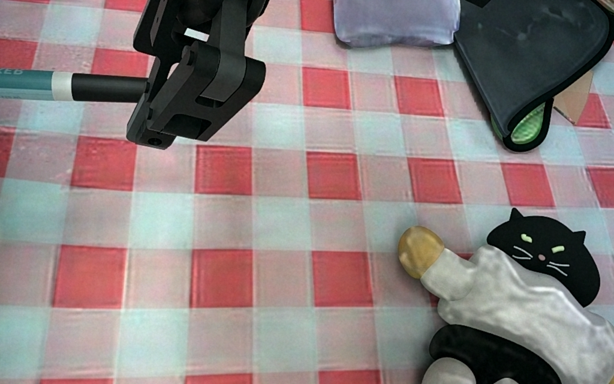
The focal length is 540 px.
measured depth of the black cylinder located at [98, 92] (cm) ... 28.6
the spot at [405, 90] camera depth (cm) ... 46.3
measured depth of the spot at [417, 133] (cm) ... 44.4
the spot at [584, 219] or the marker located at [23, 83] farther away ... spot at [584, 219]
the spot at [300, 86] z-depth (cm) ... 44.2
